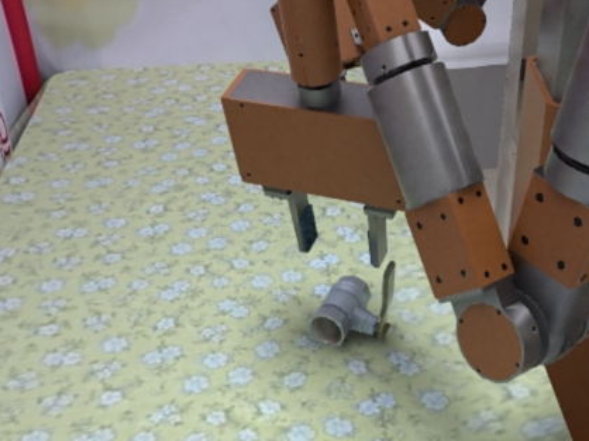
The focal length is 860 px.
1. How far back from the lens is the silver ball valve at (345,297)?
80.9 cm
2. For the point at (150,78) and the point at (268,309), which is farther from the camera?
The point at (150,78)
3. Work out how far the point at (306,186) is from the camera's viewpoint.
74.3 cm
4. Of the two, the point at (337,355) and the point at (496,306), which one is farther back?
The point at (337,355)
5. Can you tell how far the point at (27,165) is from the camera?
117.2 cm
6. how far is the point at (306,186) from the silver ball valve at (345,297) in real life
12.6 cm
